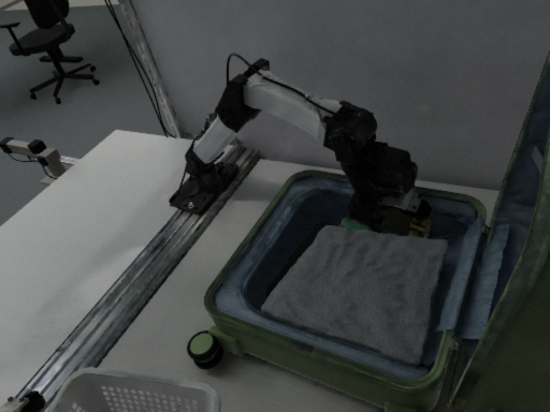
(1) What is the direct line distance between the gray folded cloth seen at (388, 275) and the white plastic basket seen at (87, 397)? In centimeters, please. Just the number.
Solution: 54.0
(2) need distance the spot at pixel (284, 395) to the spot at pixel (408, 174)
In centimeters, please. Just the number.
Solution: 43.0
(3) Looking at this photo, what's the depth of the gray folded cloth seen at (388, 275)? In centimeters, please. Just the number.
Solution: 76.0
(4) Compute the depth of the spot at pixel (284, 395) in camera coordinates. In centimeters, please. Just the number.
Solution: 76.6
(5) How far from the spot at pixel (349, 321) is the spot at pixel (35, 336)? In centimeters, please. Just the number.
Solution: 67.8
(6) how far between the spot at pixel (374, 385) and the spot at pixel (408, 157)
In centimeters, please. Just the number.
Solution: 36.3
